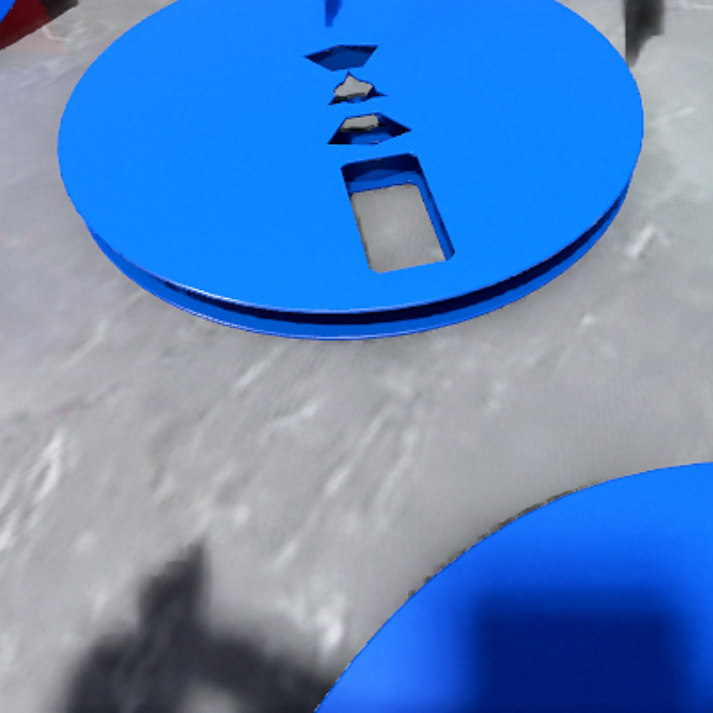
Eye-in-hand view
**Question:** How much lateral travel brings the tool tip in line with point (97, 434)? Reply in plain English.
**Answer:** It comes to 0.075 meters to the left.

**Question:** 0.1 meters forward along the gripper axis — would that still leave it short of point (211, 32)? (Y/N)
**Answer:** Y

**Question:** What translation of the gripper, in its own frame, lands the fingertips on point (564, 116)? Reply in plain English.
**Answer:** The move is 0.041 meters to the right, 0.073 meters up and 0.129 meters forward.

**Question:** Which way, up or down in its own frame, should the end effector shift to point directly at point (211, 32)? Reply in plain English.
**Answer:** In the gripper's own frame, pointing straight at point (211, 32) requires the gripper to move up.

